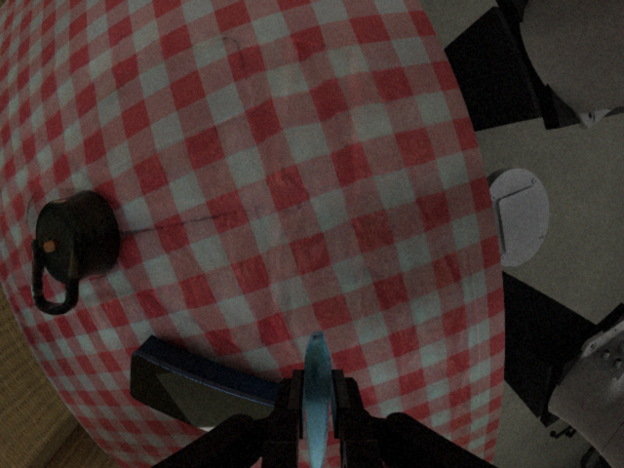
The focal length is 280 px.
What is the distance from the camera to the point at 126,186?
23.5 cm

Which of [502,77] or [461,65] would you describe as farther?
[461,65]

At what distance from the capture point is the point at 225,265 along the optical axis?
25.1 centimetres

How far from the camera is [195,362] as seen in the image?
0.258 m

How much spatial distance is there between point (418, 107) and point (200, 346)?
32.1cm

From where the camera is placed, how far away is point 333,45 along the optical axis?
21.3cm

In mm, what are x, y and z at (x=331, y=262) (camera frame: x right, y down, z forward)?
(18, 26, 252)

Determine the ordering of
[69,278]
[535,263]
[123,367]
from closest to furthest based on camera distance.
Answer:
[69,278], [123,367], [535,263]

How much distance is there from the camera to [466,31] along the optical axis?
0.269 metres

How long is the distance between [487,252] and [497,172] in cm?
32.5

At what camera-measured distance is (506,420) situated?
1231mm

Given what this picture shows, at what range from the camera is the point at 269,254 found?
0.250m

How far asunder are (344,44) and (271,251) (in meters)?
0.200

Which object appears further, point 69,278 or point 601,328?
point 601,328

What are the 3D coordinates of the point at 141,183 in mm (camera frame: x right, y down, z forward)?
(-164, -48, 235)

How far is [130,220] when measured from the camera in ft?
0.794

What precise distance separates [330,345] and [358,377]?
0.183 feet
